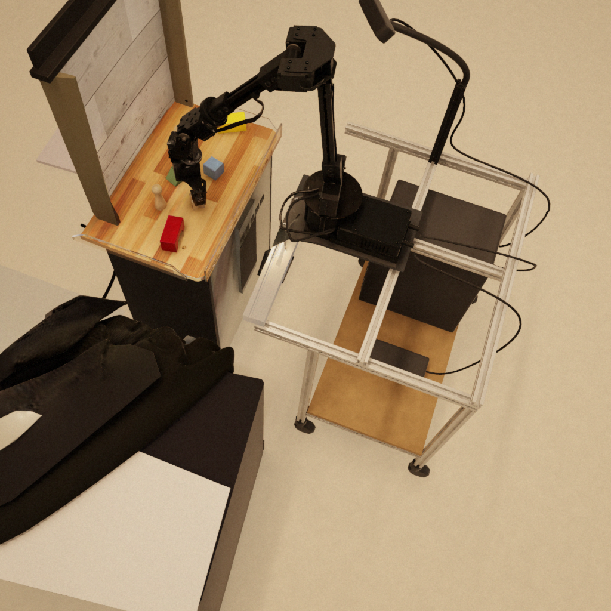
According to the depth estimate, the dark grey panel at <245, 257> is 1466 mm from the camera.
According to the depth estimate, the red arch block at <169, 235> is 1178 mm from the camera.
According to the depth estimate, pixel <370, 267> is 1444 mm from the camera.
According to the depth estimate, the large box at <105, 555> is 993 mm from the camera.
